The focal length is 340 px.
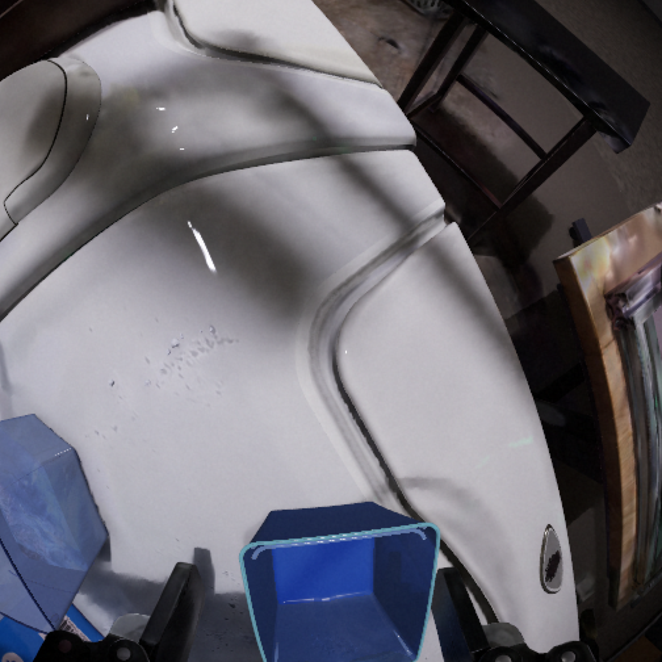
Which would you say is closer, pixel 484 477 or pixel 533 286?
pixel 484 477

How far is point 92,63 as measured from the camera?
0.359 feet

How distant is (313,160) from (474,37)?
85.6 centimetres

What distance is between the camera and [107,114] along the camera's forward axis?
0.112m

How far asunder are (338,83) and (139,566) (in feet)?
0.990

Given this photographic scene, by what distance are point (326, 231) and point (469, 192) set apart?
1087mm

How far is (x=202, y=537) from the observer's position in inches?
4.89

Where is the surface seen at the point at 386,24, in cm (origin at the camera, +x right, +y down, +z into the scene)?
(24.5, -133.4, 101.6)

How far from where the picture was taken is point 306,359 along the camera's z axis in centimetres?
13.7

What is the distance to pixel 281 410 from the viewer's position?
0.425 feet

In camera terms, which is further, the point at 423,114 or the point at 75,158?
the point at 423,114

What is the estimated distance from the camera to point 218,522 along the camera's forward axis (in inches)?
4.90

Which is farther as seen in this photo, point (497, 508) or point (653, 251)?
point (653, 251)

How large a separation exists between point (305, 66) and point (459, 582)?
27.2cm

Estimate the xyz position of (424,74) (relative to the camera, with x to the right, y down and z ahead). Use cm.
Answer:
(21.0, -57.0, 57.4)

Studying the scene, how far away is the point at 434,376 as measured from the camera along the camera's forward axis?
0.536 ft

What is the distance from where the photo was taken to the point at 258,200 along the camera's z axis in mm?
140
